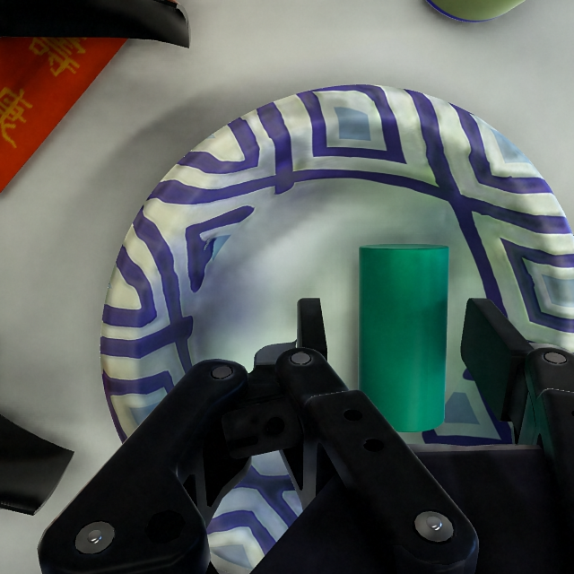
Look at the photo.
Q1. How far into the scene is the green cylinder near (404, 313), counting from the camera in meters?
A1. 0.162

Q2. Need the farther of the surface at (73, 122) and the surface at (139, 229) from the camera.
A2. surface at (73, 122)

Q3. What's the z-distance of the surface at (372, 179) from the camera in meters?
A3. 0.176

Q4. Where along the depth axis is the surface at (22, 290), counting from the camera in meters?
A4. 0.170

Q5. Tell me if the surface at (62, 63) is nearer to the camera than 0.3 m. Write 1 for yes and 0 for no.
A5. 1

